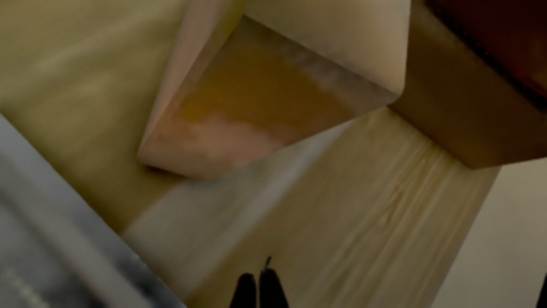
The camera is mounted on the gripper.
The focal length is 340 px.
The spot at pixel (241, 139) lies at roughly 12.2 cm from the camera.
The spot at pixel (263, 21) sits 6.2 cm from the camera.
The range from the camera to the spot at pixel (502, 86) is 22.6 cm.
